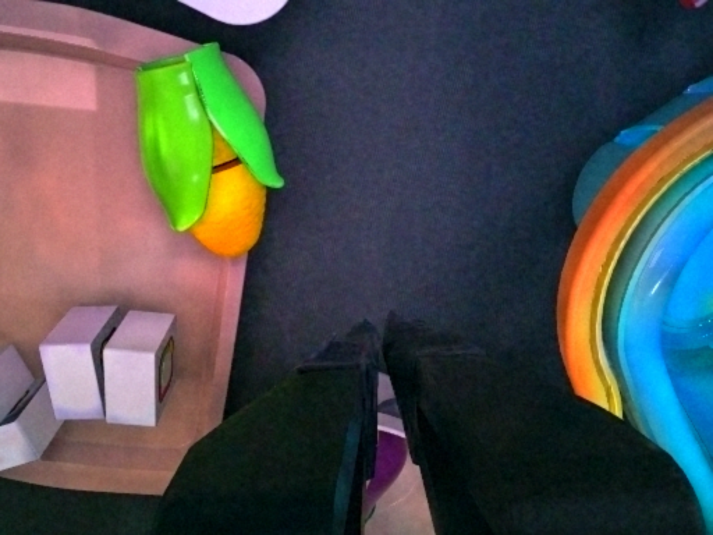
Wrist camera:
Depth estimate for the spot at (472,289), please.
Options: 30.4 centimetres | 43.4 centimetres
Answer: 30.4 centimetres
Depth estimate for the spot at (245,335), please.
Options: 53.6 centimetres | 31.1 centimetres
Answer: 31.1 centimetres
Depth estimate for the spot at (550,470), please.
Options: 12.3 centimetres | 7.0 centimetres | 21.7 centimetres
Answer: 7.0 centimetres
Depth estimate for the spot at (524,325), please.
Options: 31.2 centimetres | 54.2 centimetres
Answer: 31.2 centimetres
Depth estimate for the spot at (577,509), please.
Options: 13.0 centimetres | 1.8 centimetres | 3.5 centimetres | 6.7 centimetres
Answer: 6.7 centimetres
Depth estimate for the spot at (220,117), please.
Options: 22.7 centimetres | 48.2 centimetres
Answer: 22.7 centimetres
